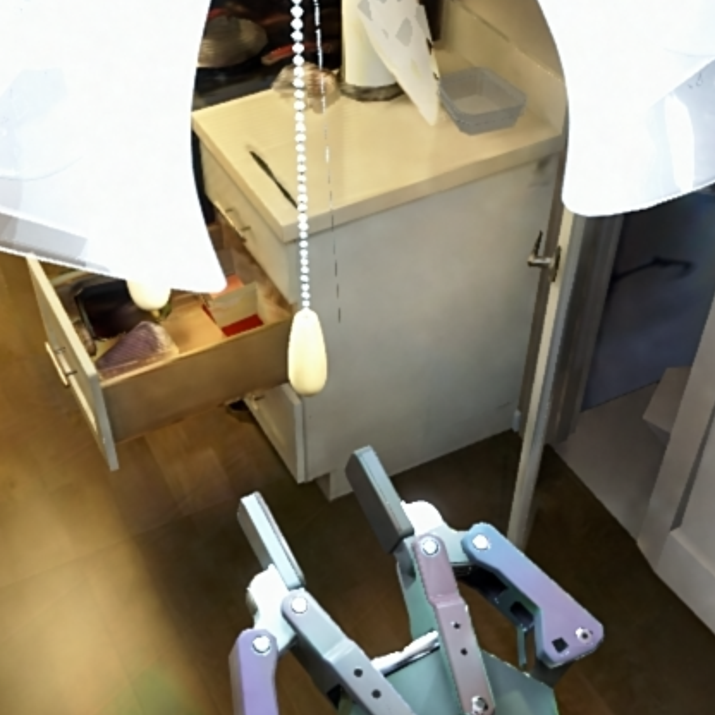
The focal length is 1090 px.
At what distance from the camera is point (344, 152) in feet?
7.48

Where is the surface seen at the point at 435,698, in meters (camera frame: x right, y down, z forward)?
(0.026, 0.115, 0.364)

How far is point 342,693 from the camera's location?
36.9cm

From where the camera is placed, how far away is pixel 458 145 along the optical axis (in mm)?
2294

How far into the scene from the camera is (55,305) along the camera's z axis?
7.442ft

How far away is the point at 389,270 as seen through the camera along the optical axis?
2333 millimetres

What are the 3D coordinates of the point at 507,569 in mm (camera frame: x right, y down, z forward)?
(53, 75, 388)

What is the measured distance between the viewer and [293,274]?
2201mm

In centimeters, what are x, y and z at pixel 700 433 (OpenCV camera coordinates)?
(68.5, 15.7, 226.9)

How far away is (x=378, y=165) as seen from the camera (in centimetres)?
224.2

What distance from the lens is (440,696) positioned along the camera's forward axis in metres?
0.36

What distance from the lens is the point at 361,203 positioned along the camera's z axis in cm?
216.2
